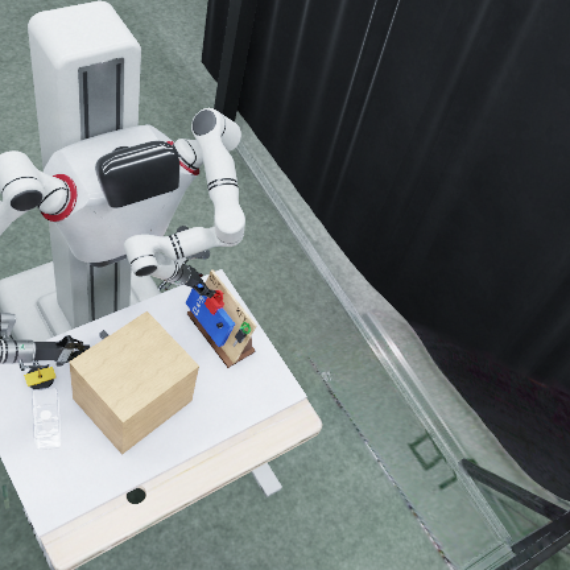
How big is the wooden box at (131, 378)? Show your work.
Actual span ≈ 31.0 cm
Edges: (88, 416), (175, 340)
Span in the image = √((175 − 88)² + (416 − 340)²) = 116 px
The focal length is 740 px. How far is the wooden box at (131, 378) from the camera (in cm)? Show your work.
Distance = focal length × actual span ÷ span in the image = 740 × 31.0 ÷ 116 = 197.8 cm
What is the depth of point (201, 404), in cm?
209.4
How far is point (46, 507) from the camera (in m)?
1.85
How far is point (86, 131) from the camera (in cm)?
170.5
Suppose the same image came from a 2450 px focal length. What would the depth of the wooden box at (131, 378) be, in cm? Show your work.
Distance = focal length × actual span ÷ span in the image = 2450 × 31.0 ÷ 116 = 654.7 cm
